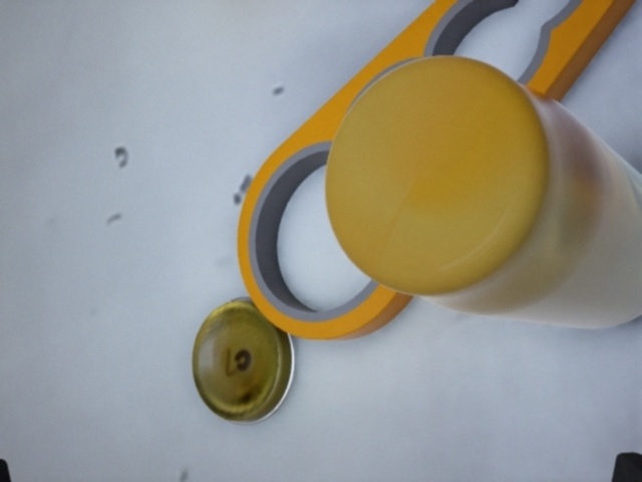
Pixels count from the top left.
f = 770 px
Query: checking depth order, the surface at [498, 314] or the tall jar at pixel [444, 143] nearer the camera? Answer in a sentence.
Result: Of the surface at [498, 314] and the tall jar at pixel [444, 143], the lower depth value goes to the tall jar at pixel [444, 143].
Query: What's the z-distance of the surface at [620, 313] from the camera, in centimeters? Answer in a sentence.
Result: Looking through the camera, the surface at [620, 313] is about 23.7 cm away.
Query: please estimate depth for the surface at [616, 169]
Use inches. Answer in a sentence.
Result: From the viewpoint of this photo, the surface at [616, 169] is 7.5 in away.
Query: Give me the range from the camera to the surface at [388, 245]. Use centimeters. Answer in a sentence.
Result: The surface at [388, 245] sits 16.3 cm from the camera.
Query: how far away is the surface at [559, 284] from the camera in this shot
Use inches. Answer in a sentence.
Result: Seen from the camera, the surface at [559, 284] lies at a depth of 6.9 in.
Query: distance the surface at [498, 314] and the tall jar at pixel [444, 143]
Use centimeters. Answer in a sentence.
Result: The 3D distance between the surface at [498, 314] and the tall jar at pixel [444, 143] comes to 4.9 cm.
